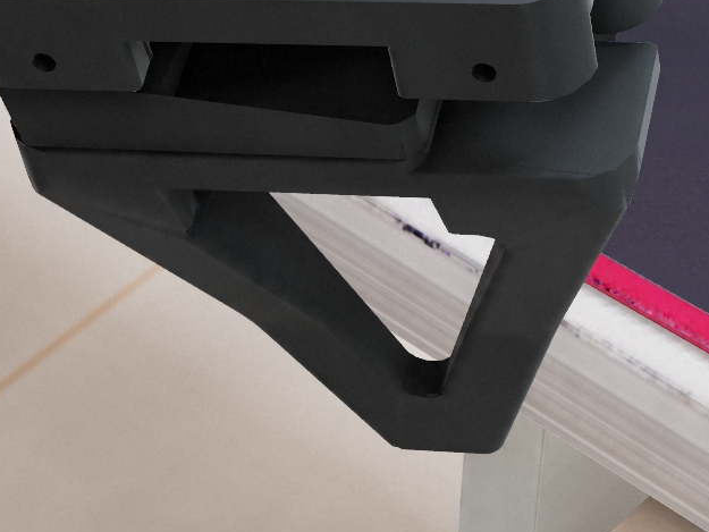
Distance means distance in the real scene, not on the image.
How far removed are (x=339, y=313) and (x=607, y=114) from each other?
5.8cm

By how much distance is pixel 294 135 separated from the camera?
0.311 metres

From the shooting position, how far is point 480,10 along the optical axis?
0.284 m

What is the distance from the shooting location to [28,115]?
318 mm

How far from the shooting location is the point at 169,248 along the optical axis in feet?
1.110

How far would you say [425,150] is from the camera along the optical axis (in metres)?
0.312

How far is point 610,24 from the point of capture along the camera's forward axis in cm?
31.7

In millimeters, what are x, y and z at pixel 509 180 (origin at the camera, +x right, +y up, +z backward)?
(16, 9, -309)

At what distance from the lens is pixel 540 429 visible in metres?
0.470

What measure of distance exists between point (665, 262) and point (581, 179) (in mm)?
148

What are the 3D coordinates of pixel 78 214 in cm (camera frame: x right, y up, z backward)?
(-3.0, 0.6, -33.2)

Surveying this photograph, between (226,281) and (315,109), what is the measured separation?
42 mm

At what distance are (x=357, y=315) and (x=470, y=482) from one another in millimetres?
134

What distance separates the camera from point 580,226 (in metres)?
0.315

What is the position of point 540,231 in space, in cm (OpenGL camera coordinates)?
(2.0, 0.4, -31.8)

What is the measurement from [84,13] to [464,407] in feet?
0.303

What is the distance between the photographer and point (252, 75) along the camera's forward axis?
0.316 m
